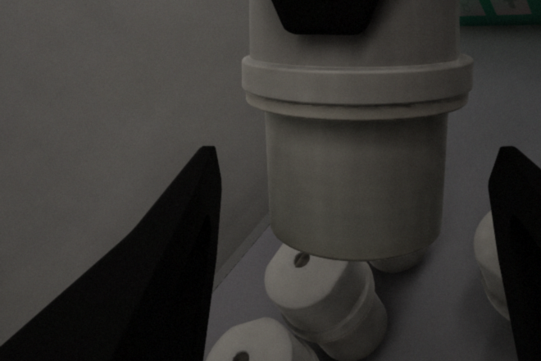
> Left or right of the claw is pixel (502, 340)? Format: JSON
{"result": "right"}
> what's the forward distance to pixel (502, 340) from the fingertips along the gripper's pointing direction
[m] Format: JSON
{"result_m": 0.029}
